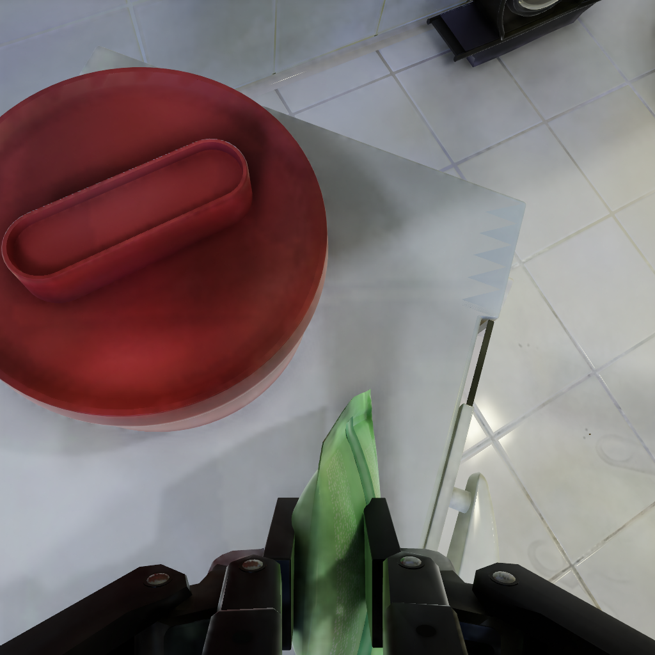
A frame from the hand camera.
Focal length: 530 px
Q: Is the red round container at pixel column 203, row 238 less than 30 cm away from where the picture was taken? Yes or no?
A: Yes
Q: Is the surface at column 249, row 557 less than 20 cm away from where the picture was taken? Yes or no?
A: Yes
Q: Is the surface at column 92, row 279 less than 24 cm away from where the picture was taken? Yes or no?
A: Yes
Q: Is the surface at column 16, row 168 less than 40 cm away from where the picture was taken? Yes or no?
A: Yes
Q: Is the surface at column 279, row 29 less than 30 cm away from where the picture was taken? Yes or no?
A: No
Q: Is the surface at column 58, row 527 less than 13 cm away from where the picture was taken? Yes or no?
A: No
